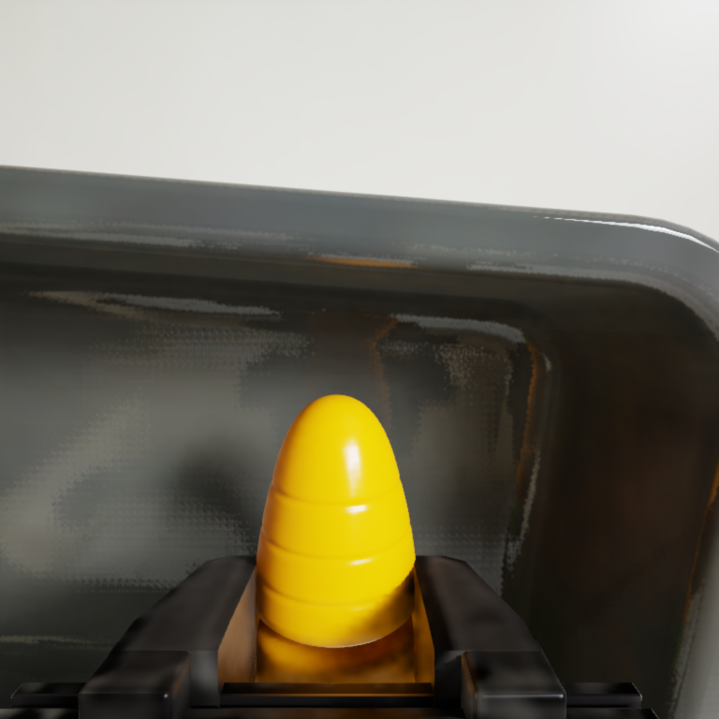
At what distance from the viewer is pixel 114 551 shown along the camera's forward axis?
0.189m

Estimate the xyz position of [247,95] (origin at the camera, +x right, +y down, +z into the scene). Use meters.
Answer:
(-0.019, -0.045, 0.101)

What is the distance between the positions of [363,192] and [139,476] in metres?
0.123

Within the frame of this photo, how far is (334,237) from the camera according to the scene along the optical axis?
0.101m

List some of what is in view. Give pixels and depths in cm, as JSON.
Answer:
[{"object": "carrot", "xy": [351, 550], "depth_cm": 11.4}]

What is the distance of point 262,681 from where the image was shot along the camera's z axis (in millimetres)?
124

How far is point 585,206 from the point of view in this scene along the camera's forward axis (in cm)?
10.5

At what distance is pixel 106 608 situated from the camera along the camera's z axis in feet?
0.636

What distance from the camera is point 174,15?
9.8 cm

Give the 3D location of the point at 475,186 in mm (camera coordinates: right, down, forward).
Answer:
(20, -30, 105)

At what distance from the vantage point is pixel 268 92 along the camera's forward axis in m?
0.101

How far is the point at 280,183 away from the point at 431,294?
0.214 feet

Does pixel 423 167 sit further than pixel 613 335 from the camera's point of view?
No

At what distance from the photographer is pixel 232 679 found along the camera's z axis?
0.103 m

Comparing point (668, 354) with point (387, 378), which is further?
point (387, 378)

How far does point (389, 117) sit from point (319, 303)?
0.239 ft

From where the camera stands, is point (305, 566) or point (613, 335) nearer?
point (305, 566)

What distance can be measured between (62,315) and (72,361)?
1.4 centimetres
